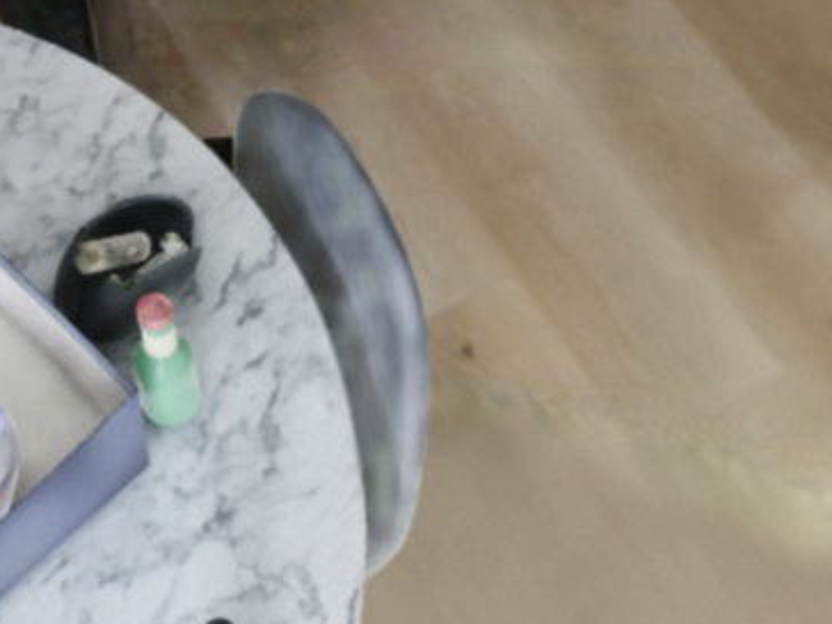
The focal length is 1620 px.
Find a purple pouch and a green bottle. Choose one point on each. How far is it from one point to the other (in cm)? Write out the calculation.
Purple pouch: at (3, 440), depth ~ 118.9 cm
Green bottle: at (168, 355), depth ~ 122.9 cm
Offset in the image plane ~ 12.9 cm
Depth offset = 122.9 - 118.9 = 4.0 cm
Total distance = sqrt(offset in the image plane**2 + depth offset**2) = sqrt(12.9**2 + 4.0**2) = 13.5 cm
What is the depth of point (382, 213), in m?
1.367
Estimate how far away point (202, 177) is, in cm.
144.8
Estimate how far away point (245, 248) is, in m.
1.411
